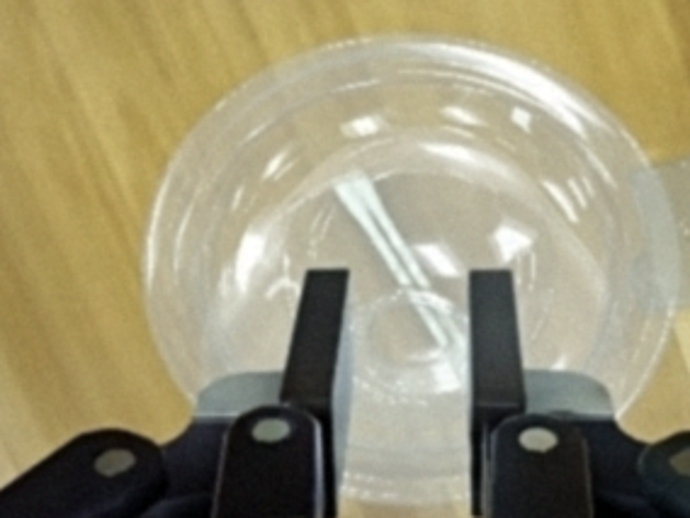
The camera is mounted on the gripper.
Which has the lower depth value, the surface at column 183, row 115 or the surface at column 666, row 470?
surface at column 666, row 470
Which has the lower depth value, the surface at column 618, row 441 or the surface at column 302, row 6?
surface at column 618, row 441
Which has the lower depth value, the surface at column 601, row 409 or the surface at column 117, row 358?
surface at column 601, row 409
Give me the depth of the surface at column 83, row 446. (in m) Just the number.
0.139
